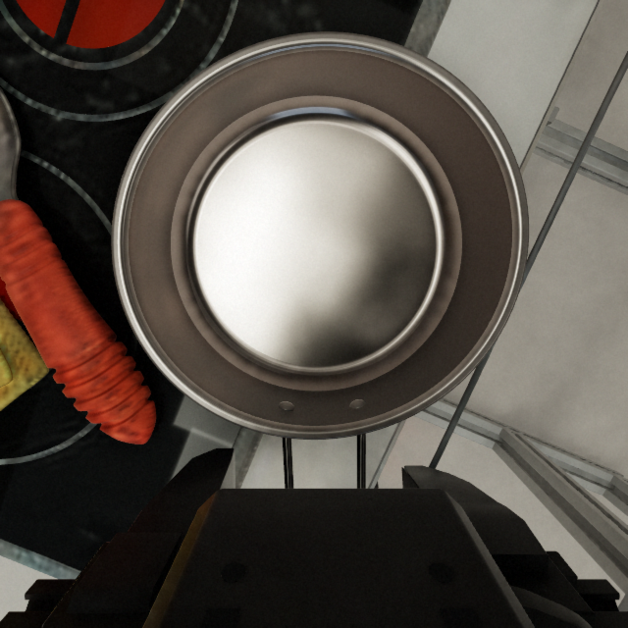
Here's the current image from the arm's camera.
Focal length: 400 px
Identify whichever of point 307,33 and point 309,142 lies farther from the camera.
Probably point 309,142.
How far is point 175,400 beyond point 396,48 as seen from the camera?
Close to 44 millimetres.
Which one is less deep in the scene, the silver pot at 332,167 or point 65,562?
Closer: the silver pot at 332,167
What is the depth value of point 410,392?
Depth: 106 millimetres.
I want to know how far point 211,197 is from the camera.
Approximately 120 millimetres.
